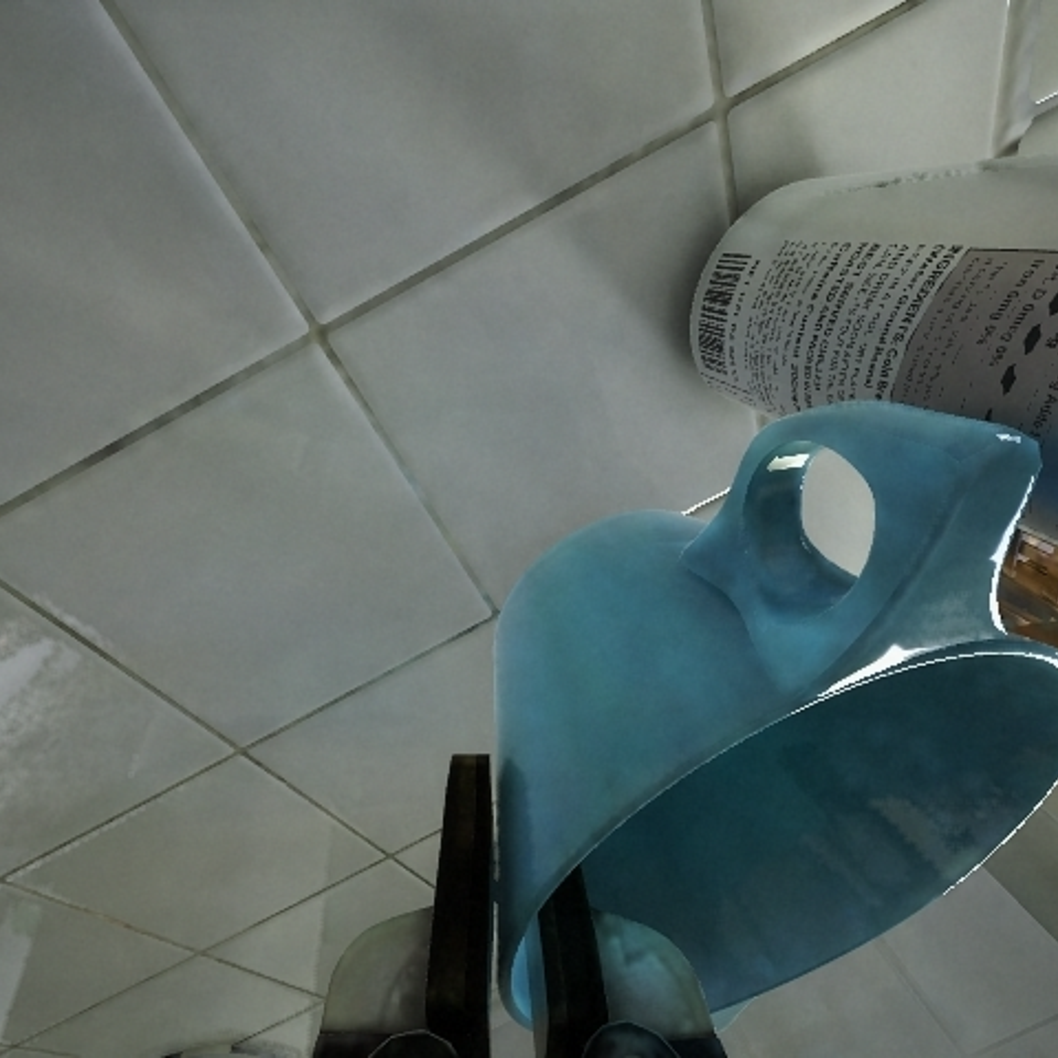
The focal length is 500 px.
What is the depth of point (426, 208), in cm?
11.7
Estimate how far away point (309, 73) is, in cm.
10.1
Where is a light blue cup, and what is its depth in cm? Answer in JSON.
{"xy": [805, 759], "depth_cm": 11.9}
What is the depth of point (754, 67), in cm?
11.7
